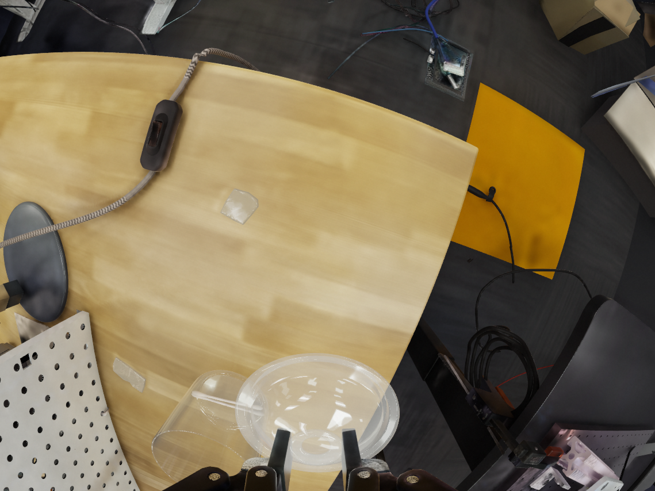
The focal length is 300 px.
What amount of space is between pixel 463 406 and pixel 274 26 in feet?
4.042

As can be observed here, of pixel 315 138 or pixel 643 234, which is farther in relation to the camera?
pixel 643 234

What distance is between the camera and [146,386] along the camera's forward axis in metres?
0.272

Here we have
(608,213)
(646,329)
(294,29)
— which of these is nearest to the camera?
(646,329)

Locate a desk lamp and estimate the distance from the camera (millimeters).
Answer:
[39,279], 243 millimeters

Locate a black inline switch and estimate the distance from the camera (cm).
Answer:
[159, 156], 21.9 cm

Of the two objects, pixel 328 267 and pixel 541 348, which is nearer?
pixel 328 267

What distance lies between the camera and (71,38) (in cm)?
82.1

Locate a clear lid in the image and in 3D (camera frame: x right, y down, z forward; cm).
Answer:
(339, 384), at (0.6, 6.9, 13.9)

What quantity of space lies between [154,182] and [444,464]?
67.12 inches

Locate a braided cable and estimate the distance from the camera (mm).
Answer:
(238,58), 268 mm

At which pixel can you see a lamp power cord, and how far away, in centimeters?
(106, 208), 22.4 centimeters

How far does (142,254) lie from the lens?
0.248 metres

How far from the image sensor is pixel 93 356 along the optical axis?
260 mm

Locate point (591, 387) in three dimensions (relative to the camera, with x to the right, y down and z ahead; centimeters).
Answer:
(32.4, 17.4, 24.0)

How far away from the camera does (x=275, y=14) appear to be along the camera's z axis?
85.8 centimetres

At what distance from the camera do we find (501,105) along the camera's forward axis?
36.21 inches

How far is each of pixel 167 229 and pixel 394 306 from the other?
214 mm

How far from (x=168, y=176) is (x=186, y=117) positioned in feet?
0.179

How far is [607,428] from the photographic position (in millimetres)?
248

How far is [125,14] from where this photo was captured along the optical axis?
0.823 m

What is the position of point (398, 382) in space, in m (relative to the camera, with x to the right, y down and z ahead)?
(0.283, 0.541, 1.091)
